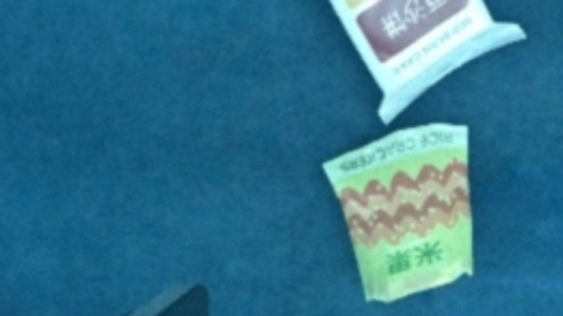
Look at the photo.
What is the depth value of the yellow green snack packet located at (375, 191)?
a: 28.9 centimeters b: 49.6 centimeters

a

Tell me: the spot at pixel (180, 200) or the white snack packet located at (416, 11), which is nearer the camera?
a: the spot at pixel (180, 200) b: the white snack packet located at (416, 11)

b

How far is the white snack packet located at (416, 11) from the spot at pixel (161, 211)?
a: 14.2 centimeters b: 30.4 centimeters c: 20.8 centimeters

c

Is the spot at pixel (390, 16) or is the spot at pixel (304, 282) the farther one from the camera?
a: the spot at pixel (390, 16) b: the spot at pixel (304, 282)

b

